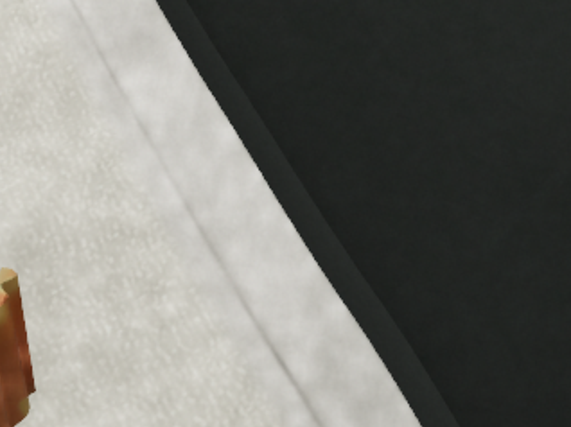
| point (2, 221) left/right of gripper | left |
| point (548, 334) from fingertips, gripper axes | 3.3cm right, 4.4cm down and 5.6cm forward |
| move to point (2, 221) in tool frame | 6.0cm left, 2.8cm down and 6.7cm forward |
